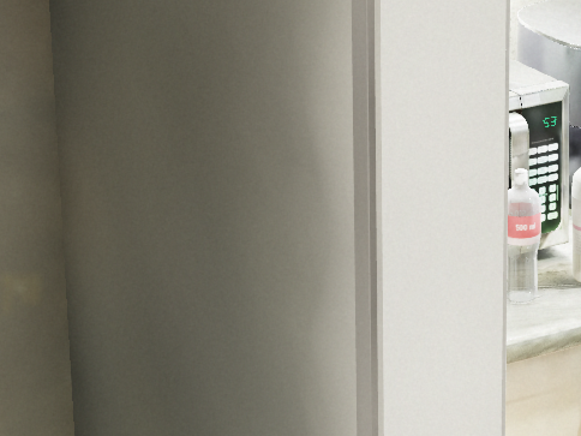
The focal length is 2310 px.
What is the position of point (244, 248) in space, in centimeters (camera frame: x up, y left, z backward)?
(-3.9, 6.0, -298.6)

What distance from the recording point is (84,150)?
346.9 cm

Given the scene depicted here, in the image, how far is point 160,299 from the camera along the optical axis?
129.61 inches

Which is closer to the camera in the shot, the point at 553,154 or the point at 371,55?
the point at 371,55

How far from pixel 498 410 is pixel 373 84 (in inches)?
18.05

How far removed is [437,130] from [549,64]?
113.2cm

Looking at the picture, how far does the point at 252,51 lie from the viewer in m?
2.85

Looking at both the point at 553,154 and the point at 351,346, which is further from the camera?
the point at 553,154

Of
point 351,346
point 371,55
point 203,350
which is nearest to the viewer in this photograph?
point 371,55

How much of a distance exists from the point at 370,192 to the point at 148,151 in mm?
688

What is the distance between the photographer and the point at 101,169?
3.42m

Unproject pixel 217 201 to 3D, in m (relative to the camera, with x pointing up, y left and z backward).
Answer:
(0.022, 0.095, -3.038)

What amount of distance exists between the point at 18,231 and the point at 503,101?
1170 millimetres

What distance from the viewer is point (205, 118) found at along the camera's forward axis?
3.02 metres

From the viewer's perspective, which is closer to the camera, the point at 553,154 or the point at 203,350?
the point at 203,350

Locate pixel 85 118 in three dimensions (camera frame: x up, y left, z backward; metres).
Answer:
(0.148, 0.304, -3.439)

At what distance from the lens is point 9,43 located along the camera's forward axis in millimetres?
3486

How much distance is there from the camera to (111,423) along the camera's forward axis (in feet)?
11.74

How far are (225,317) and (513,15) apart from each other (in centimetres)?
102.6

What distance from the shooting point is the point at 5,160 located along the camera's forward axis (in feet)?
11.62

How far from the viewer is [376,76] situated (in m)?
2.56

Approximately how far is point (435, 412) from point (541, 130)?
0.86m

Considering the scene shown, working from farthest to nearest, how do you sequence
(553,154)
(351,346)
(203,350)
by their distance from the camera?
(553,154) → (203,350) → (351,346)
